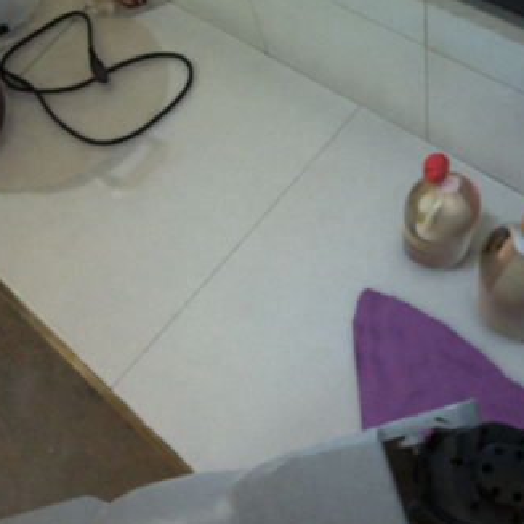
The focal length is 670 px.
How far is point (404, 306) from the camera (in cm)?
91.5
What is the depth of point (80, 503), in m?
0.600
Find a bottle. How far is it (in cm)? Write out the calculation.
Location: (425, 236)
Edges: (403, 205), (472, 231)
Apparent size = sqrt((472 - 403)^2 + (231 - 205)^2) = 74 px
Real size: about 8.8 cm
Distance from the camera = focal length * real size / apparent size = 670 * 8.8 / 74 = 79.7 cm
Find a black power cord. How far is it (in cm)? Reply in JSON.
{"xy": [98, 69], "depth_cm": 119.9}
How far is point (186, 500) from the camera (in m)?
0.499
